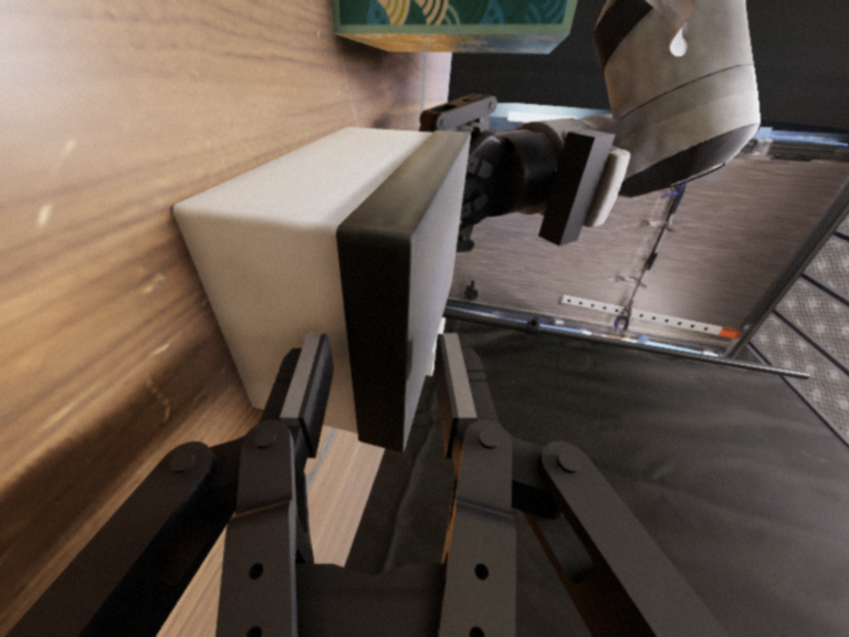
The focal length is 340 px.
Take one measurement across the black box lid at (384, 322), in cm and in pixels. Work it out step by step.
Physical size ~ 13.3 cm
Edge pixels: (369, 444), (406, 158)
Size in the image = sqrt((406 - 369)**2 + (444 - 158)**2) = 288 px
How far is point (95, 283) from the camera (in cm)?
9.7
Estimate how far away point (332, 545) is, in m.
0.383
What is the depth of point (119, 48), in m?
0.092
